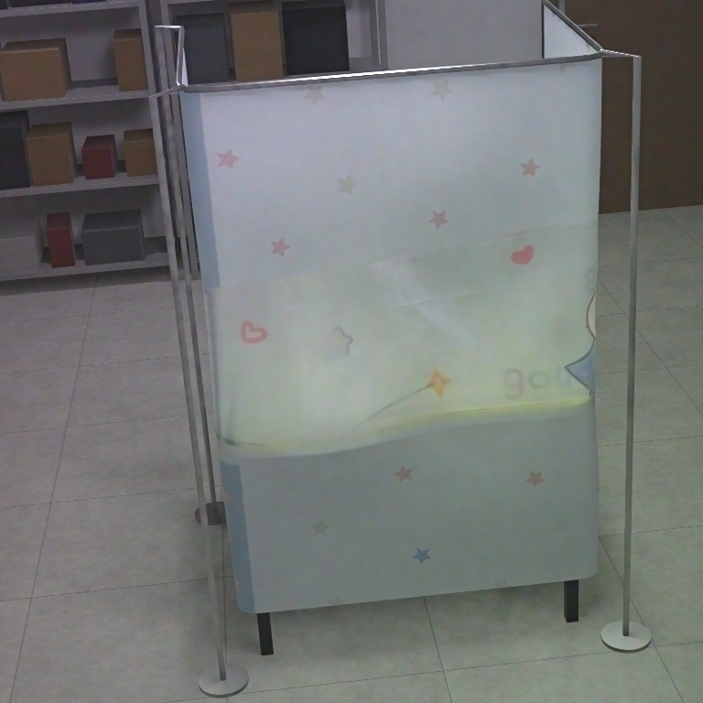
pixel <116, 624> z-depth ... 4.1 m
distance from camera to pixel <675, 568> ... 4.2 m
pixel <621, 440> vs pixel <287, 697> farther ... Pixel <621, 440>
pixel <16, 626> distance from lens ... 4.1 m
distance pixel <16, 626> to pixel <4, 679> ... 0.3 m
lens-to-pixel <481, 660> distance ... 3.8 m
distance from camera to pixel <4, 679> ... 3.9 m
